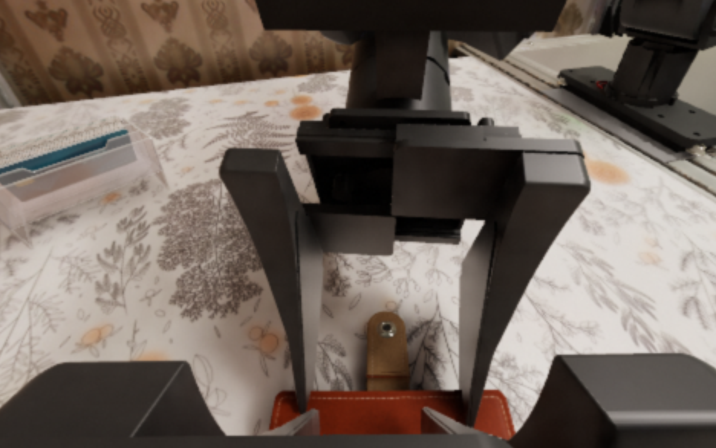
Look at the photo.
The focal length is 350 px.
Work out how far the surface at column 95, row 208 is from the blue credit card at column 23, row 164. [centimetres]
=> 6.6 centimetres
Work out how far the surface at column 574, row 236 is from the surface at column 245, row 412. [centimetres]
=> 24.9 centimetres
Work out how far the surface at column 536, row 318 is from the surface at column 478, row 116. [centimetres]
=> 27.1 centimetres
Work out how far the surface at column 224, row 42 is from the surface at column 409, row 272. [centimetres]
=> 48.3 centimetres
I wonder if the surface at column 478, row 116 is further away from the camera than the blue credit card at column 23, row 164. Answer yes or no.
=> yes
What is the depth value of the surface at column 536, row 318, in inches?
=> 8.6 inches
